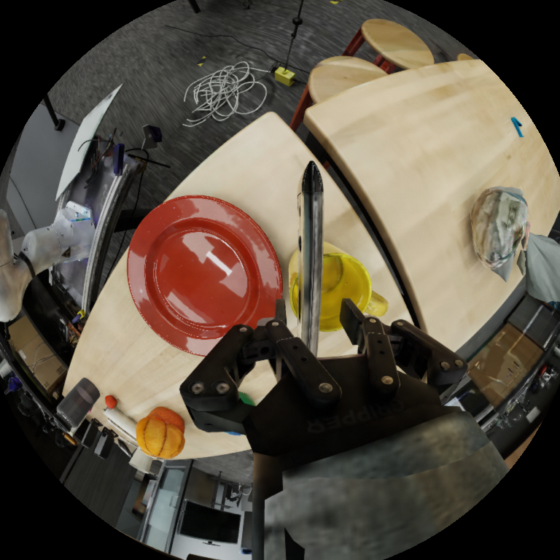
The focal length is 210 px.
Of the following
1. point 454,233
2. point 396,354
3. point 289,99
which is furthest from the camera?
point 289,99

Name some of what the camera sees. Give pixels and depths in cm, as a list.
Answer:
- spirit level [310, 284]: 15.6 cm
- dark grey bottle [85, 395]: 37.5 cm
- dark speaker [110, 437]: 51.7 cm

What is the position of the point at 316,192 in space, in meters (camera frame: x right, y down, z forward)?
(0.025, -0.061, 0.133)

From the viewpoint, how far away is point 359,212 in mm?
1159

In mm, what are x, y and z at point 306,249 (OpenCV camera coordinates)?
(19, -22, 145)

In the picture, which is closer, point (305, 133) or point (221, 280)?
point (221, 280)

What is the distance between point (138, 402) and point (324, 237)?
663 mm

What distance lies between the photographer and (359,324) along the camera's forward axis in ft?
0.417

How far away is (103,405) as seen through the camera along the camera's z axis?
18.68 inches

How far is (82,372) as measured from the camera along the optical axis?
417mm

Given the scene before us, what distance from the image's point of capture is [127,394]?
423 millimetres

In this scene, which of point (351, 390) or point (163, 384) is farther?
point (163, 384)

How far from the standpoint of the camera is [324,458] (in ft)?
0.096

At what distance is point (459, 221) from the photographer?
26.1 cm

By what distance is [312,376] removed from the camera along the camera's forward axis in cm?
7.1

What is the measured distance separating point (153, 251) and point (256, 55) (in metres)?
1.541

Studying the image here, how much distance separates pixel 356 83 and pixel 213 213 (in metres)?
0.648

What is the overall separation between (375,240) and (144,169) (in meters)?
1.276
